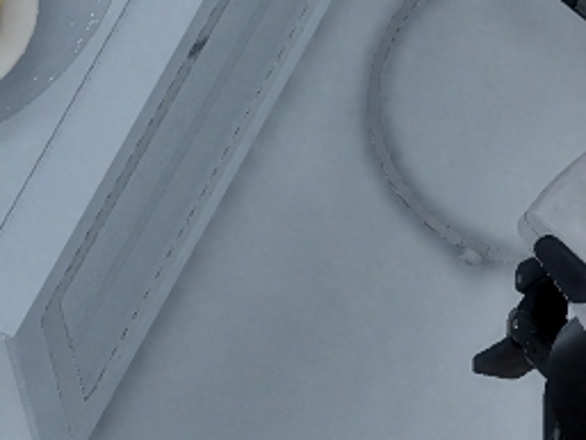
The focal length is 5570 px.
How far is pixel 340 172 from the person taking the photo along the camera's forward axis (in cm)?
280.3

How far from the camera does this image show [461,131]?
2807 mm

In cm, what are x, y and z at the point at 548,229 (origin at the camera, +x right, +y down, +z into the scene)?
(9.9, 0.4, 215.6)

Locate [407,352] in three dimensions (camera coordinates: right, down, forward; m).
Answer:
(0.057, 0.066, 2.769)

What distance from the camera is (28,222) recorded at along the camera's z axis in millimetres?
2525

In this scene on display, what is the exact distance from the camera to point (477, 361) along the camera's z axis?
7.679 ft

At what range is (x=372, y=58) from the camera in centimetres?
282.2

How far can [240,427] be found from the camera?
2.760 meters

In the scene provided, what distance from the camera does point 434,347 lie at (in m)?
2.769

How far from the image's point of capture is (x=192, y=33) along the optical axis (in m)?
2.568

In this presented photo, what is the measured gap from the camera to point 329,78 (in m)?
2.820
